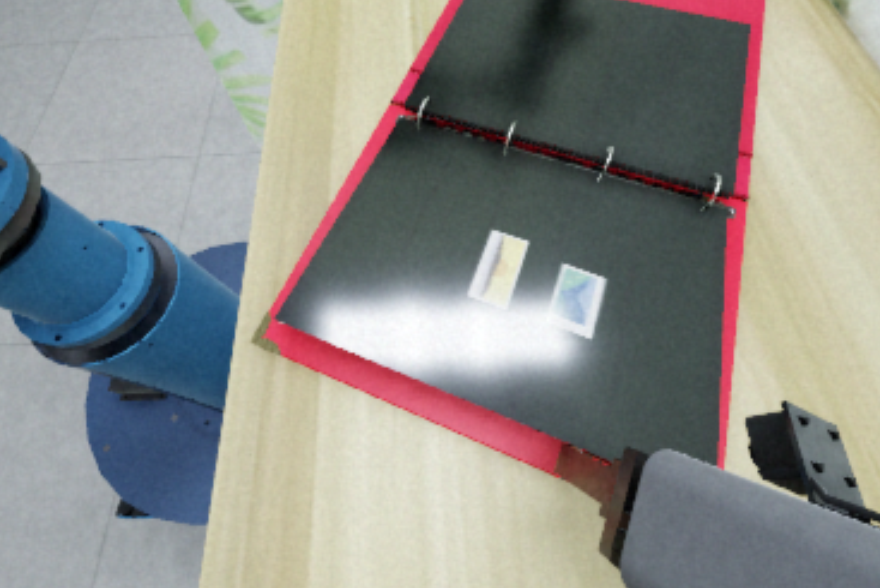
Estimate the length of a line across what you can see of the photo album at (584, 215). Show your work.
Real size: about 32.6 cm
Endpoints: (348, 174), (743, 243)
Size in the image = sqrt((743 - 348)^2 + (243 - 174)^2) = 401 px
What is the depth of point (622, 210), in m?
0.334
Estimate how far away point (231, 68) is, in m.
0.939
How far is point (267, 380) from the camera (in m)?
0.304
